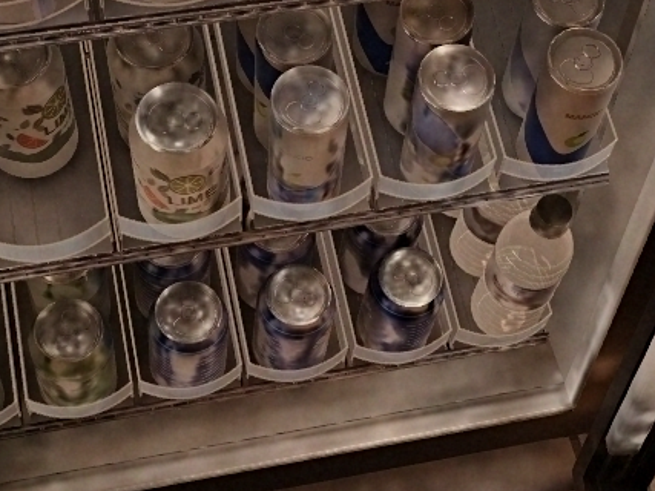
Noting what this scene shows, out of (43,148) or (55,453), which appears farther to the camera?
(55,453)

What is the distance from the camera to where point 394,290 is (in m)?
1.175

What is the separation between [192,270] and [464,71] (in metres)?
0.334

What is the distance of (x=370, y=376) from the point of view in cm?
133.5

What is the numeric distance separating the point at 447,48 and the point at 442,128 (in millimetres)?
54

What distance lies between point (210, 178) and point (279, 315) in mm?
229

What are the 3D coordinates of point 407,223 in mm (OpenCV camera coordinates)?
(68, -19, 1204)

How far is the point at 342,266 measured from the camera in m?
1.279

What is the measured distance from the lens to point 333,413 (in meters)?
1.311

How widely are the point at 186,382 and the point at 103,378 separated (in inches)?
2.81

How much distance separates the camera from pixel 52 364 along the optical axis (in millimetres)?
1126

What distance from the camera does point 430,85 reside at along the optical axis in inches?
37.17

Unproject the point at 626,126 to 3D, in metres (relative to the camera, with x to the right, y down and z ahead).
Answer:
(0.234, -0.093, 1.096)

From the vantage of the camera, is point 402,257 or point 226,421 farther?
point 226,421

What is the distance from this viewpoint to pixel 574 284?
1.272 metres

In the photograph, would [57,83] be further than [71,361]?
No

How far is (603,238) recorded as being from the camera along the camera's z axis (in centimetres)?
118.2
